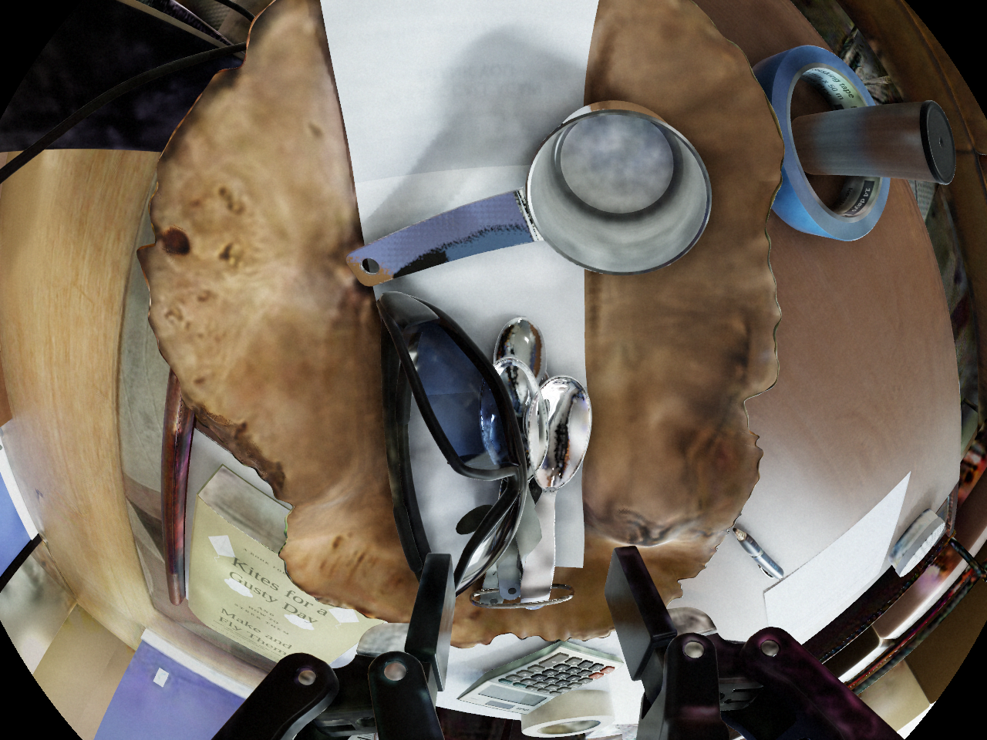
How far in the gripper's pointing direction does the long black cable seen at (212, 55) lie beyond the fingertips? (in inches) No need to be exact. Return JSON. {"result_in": 4}
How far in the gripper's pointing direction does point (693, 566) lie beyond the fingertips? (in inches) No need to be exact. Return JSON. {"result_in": 2}
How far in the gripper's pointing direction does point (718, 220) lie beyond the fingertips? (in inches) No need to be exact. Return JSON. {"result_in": 1}
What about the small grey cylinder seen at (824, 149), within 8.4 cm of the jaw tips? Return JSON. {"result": false}
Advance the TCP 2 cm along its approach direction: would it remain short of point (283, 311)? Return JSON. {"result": true}
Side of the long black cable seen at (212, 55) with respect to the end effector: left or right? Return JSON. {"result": "left"}
